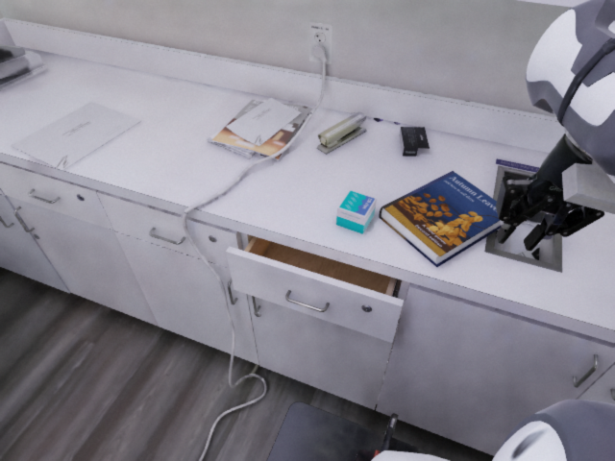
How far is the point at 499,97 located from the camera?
122.5 cm

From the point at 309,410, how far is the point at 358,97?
0.94 meters

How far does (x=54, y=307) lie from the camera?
6.328ft

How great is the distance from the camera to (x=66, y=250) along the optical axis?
157.1 centimetres

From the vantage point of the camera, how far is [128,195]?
3.843 feet

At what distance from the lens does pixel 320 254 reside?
1.03 m

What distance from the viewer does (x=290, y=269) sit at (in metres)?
1.03

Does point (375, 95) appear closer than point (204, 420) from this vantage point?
Yes

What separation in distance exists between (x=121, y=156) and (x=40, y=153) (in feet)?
0.78

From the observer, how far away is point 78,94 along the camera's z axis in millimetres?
1509

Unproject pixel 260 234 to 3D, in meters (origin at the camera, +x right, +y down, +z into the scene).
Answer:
(-0.115, 0.011, 1.068)

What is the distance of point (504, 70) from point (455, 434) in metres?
1.12

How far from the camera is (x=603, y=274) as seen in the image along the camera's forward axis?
0.94 m

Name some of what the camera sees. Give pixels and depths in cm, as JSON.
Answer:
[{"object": "large envelope", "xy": [79, 141], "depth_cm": 130.3}, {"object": "dark blue book", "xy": [459, 212], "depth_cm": 101.9}, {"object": "drawer", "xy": [13, 183], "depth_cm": 137.6}]

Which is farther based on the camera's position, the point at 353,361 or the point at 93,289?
the point at 93,289

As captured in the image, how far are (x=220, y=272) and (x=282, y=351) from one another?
0.39 metres

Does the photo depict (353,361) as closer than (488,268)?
No

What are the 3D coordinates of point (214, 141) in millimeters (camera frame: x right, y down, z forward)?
(-270, -259, 1262)
